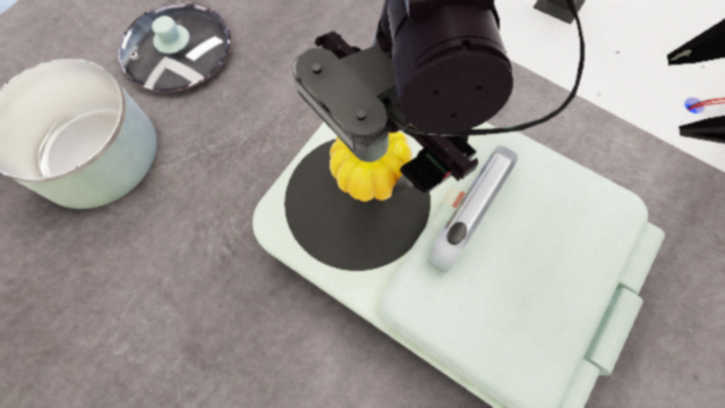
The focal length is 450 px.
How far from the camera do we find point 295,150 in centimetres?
58.0

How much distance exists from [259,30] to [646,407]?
0.669m

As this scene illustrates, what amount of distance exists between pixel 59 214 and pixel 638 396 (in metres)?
0.693

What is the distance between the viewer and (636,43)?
631 millimetres

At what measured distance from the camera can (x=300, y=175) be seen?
0.506 meters

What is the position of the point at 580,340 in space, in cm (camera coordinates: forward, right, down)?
(40.4, 19.7, 12.3)

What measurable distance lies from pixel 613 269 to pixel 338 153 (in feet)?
0.931

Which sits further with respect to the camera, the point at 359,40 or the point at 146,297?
the point at 359,40

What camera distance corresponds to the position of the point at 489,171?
0.423m

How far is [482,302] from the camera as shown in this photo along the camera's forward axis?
1.365 ft

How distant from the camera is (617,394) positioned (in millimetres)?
466

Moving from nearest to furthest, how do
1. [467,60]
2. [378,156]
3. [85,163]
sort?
[467,60] < [378,156] < [85,163]

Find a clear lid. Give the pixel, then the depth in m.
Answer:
[187,56], 0.616 m

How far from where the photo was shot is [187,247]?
0.535 m

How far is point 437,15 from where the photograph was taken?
23.3 centimetres

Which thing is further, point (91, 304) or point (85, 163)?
point (91, 304)

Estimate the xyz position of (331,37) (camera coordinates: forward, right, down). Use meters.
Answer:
(0.381, -0.026, -0.141)

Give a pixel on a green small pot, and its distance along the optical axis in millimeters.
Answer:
[107, 151], 495 millimeters
